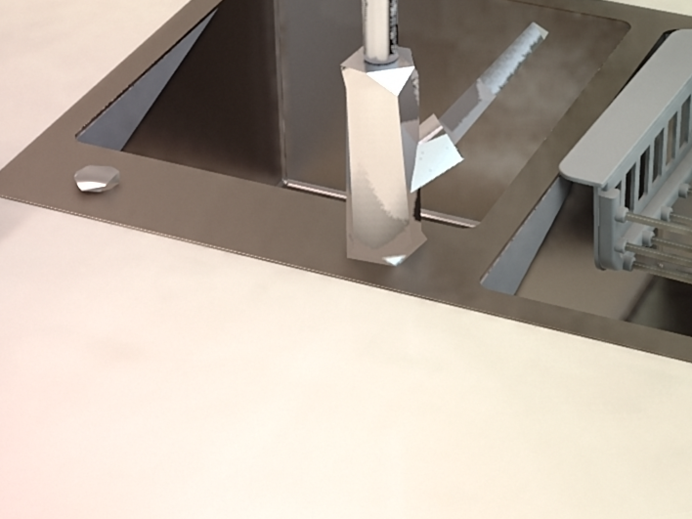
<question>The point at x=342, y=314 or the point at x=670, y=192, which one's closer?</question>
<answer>the point at x=342, y=314</answer>
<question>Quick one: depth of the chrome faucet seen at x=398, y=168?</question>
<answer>1.45 metres</answer>
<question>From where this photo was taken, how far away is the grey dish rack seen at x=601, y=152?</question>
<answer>1.58 metres</answer>
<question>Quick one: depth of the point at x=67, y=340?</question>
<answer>1.42 metres</answer>
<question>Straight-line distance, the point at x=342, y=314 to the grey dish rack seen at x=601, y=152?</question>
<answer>0.25 metres</answer>
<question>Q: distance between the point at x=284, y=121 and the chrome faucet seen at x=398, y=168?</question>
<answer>0.49 metres</answer>
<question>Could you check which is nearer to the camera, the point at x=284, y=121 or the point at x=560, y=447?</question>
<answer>the point at x=560, y=447</answer>
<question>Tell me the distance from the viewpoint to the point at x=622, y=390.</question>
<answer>1.37 metres</answer>
